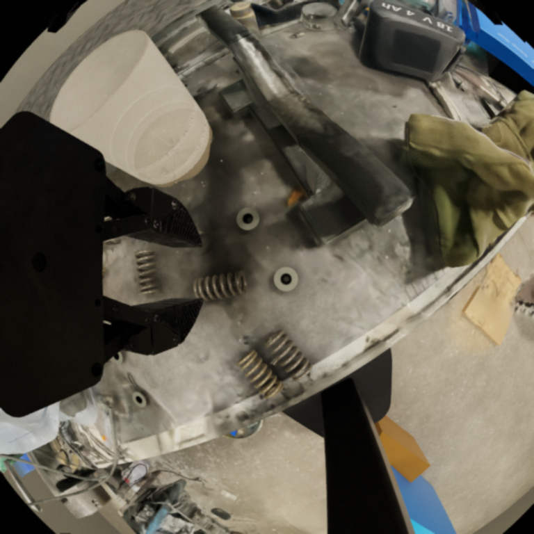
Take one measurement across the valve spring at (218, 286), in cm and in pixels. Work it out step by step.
Real size ≈ 5.7 cm
Opposite edges: (194, 291), (246, 282)
Apparent size = √((246 - 194)² + (291 - 282)²) = 53 px
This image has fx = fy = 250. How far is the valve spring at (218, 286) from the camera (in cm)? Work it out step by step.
Depth = focal length × real size / apparent size = 250 × 5.7 / 53 = 26.9 cm
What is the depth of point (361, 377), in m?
0.914
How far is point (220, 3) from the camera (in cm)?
26.7
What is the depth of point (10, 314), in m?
0.036
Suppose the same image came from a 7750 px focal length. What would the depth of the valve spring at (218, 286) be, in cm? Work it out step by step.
Depth = focal length × real size / apparent size = 7750 × 5.7 / 53 = 833.5 cm
